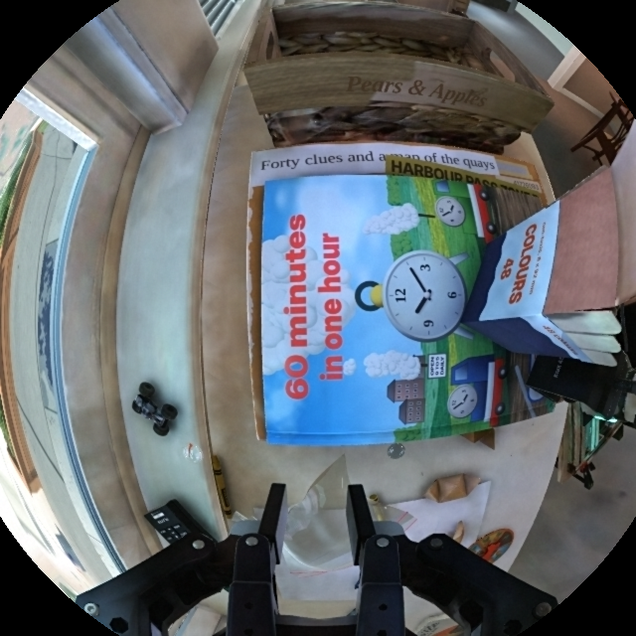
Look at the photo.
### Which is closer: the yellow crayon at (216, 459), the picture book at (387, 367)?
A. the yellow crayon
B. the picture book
B. the picture book

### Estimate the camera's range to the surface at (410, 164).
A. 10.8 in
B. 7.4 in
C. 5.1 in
B. 7.4 in

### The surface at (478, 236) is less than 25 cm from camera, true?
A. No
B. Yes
B. Yes

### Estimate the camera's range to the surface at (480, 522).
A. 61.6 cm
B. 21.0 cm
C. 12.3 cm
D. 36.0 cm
B. 21.0 cm

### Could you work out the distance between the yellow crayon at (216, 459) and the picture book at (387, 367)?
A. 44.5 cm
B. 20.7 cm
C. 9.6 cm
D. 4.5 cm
B. 20.7 cm

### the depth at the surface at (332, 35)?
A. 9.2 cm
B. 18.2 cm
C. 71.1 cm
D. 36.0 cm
B. 18.2 cm

